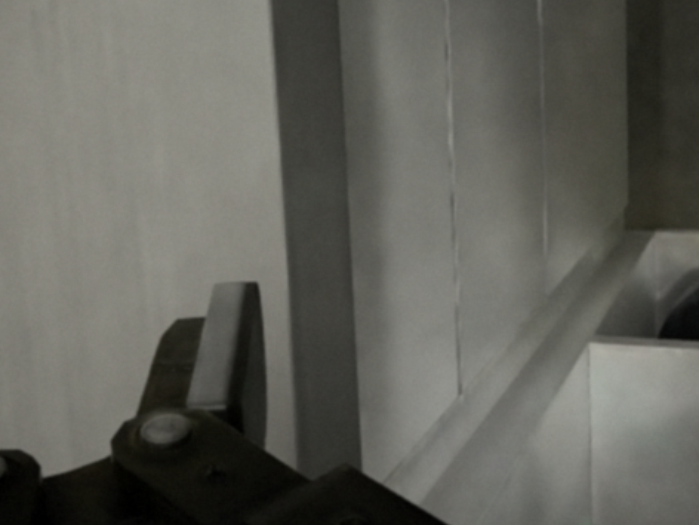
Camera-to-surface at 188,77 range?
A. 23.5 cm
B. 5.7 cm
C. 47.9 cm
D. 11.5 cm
A
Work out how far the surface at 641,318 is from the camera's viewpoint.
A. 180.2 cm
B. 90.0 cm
B
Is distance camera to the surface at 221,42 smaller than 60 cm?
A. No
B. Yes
B
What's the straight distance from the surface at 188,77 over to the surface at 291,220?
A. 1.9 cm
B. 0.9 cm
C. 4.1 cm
C
